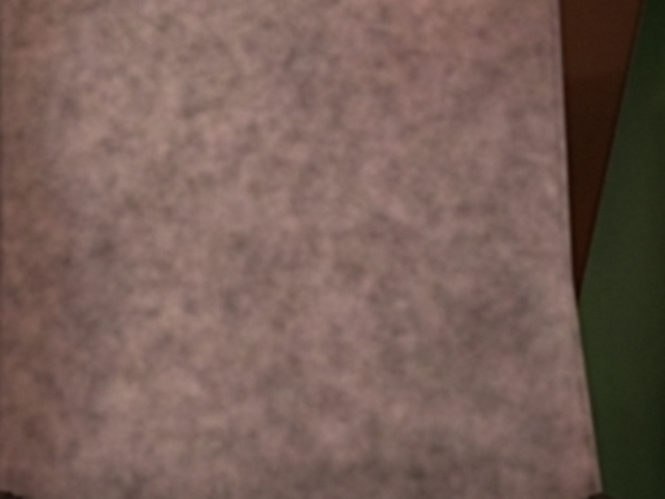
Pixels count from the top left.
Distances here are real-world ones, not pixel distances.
Input: I'd like to know the distance between pixel x=585, y=345 and pixel x=0, y=283. Use a full sentence.
Output: Pixel x=585, y=345 and pixel x=0, y=283 are 16.8 centimetres apart.
Input: What's the depth to pixel x=0, y=283? Use a full sentence.
Output: Seen from the camera, pixel x=0, y=283 lies at a depth of 11.7 centimetres.
Input: For the log: distance between pixel x=404, y=57 and pixel x=85, y=60? Use a full sentence.
Output: The distance from pixel x=404, y=57 to pixel x=85, y=60 is 3.9 centimetres.
Input: What distance is there between pixel x=147, y=497 and pixel x=553, y=339? Use a full sentence.
Output: Measured in 3D, the distance from pixel x=147, y=497 to pixel x=553, y=339 is 4.9 centimetres.
Input: What's the camera depth reading for pixel x=404, y=57? Use a full sentence.
Output: The camera is separated from pixel x=404, y=57 by 12.2 centimetres.
